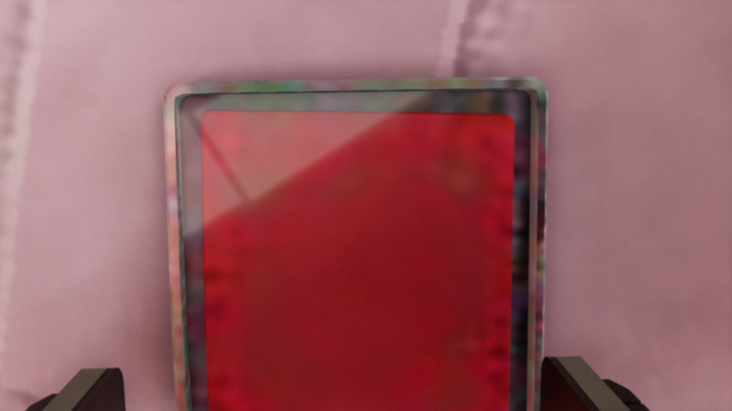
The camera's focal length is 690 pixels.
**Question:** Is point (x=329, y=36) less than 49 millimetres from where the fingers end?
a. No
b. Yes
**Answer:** a.

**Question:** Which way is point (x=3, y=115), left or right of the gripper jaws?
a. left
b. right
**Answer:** a.

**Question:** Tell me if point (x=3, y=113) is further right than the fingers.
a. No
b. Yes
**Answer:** a.

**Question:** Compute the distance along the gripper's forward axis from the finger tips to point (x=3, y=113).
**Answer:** 1.5 centimetres.

